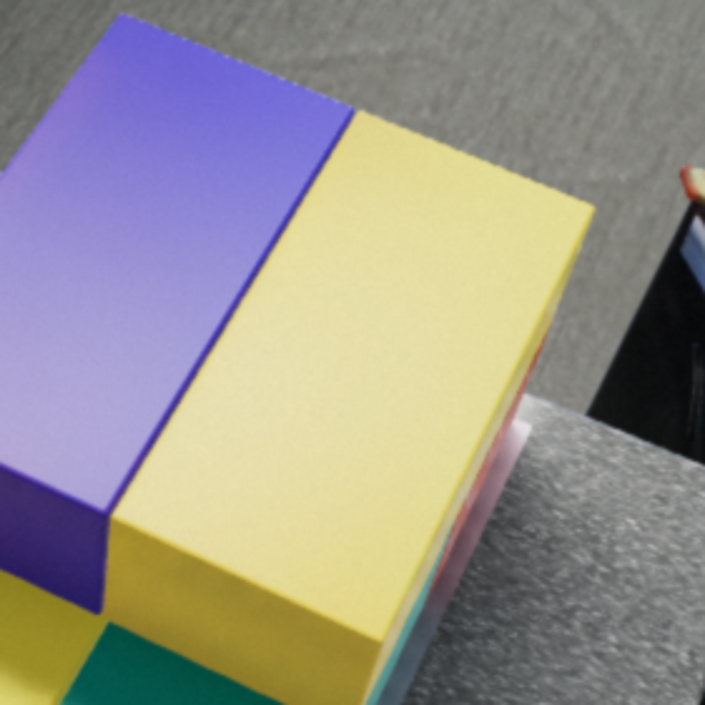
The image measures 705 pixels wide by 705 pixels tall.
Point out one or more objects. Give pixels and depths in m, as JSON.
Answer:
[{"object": "purple block", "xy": [134, 151], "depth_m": 0.641}, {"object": "big yellow block", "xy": [382, 309], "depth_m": 0.616}]

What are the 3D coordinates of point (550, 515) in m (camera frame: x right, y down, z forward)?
(0.077, 0.064, 0.738)

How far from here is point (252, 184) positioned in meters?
0.640

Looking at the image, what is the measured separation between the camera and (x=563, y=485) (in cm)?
74.7

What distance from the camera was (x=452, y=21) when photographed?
7.032 ft

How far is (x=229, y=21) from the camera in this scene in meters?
2.095

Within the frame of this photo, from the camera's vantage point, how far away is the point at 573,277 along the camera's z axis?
1.948 m

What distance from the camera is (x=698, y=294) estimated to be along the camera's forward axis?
1.354 meters

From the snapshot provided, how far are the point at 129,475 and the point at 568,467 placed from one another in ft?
0.795

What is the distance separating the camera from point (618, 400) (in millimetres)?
1499

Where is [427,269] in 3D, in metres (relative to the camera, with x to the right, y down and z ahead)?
(0.025, -0.027, 0.629)

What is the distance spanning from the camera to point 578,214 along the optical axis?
0.652 meters

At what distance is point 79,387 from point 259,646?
0.322 ft

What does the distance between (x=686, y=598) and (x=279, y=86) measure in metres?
0.249
